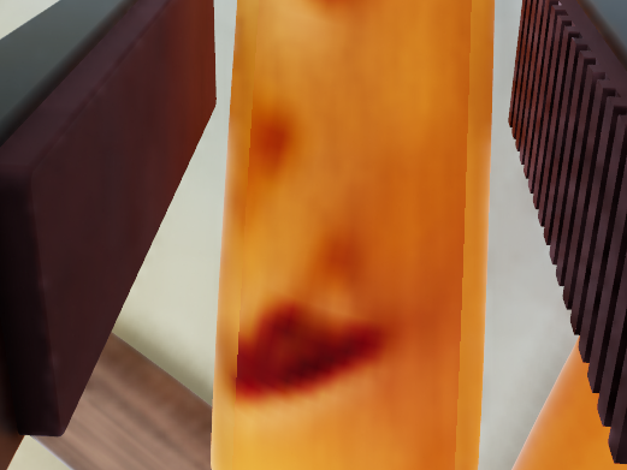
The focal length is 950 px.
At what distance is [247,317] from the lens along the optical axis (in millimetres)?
118

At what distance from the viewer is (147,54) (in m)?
0.09

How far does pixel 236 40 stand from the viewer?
115 millimetres

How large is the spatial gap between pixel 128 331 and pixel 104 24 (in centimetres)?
13.9

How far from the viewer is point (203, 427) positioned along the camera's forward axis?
0.20 metres

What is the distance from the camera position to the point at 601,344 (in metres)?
0.07

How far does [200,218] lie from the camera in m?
0.20

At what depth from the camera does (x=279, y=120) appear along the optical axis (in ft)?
0.36

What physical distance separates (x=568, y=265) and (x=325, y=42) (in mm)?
37

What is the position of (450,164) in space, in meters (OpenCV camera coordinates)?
(0.016, -0.008, 0.110)

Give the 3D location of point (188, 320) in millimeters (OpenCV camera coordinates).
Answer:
(-27, 19, 212)

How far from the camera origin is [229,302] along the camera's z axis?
0.12 meters

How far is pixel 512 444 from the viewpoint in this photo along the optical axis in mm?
207

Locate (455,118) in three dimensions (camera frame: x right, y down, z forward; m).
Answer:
(0.016, -0.013, 0.109)
